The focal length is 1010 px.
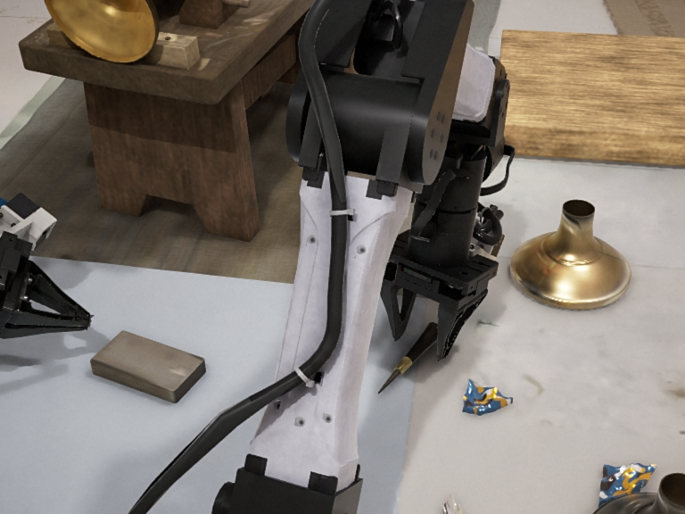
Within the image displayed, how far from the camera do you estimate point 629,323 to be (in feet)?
3.344

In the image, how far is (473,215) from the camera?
90.4 cm

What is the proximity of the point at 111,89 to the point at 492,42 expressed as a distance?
0.707 m

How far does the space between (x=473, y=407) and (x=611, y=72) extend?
0.651m

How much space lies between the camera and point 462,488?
84.7 centimetres

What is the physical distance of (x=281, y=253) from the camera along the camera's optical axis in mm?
1127

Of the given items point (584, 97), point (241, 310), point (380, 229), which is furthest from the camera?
point (584, 97)

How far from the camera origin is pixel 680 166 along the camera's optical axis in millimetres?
1268

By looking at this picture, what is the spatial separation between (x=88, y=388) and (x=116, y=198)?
1.000ft

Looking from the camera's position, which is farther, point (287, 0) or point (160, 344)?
point (287, 0)

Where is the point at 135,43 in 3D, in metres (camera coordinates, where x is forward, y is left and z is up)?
(0.976, 0.201, 0.207)

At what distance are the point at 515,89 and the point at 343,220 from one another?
79.2 centimetres

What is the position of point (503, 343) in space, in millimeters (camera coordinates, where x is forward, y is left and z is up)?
(998, -159, -85)

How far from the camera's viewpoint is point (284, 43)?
1.320 m

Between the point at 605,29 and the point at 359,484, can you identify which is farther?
the point at 605,29

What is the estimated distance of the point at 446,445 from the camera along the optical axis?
34.92 inches

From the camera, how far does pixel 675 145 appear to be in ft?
4.076
